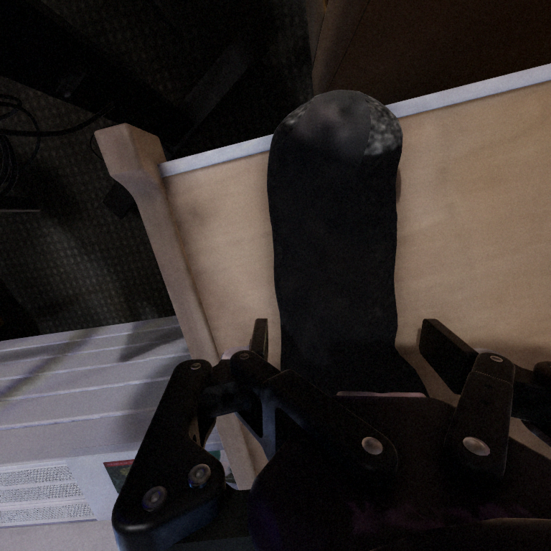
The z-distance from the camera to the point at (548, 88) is fourteen centimetres.
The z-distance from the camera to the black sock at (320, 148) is thirteen centimetres.
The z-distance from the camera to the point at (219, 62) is sixty-seven centimetres.
